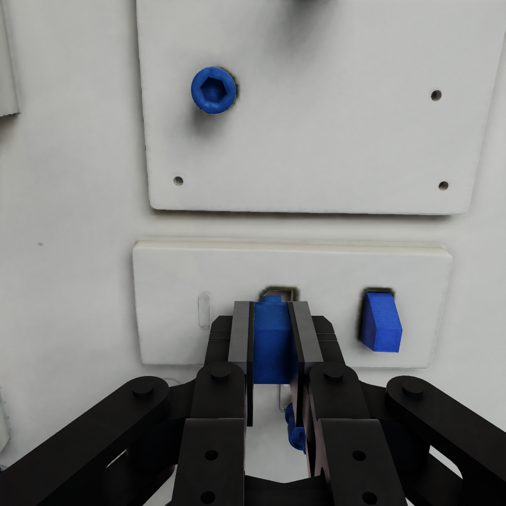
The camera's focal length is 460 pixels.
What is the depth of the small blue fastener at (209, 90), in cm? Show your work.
Real size ≈ 1.3 cm
Endpoints: (190, 90), (236, 90)
Size in the image = 236 - 190 = 46 px
Depth = focal length × real size / size in the image = 460 × 1.3 / 46 = 13.0 cm
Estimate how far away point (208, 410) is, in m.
0.103
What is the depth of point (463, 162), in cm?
15.3
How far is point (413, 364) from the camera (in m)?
0.184
